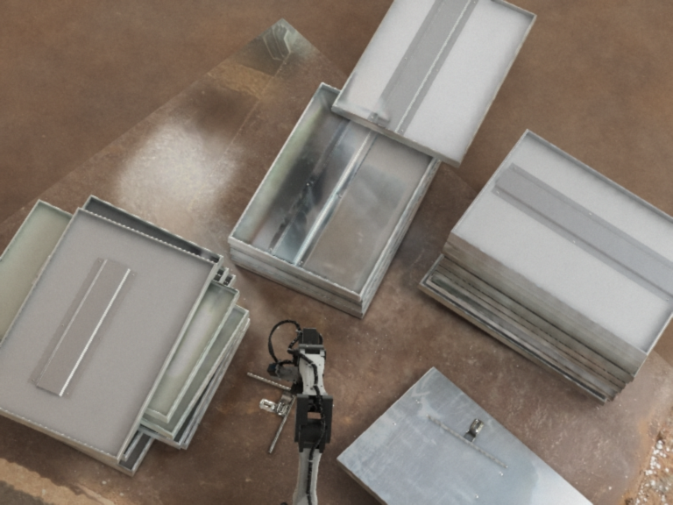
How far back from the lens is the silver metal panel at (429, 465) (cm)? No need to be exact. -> 420 centimetres
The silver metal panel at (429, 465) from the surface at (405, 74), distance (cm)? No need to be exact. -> 125 centimetres
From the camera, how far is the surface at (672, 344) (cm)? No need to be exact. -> 453 centimetres
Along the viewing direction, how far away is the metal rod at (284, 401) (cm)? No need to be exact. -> 431 centimetres
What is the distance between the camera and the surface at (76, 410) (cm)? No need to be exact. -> 402 centimetres
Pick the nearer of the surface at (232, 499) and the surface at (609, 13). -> The surface at (232, 499)
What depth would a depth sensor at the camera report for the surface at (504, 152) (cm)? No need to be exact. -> 479 centimetres
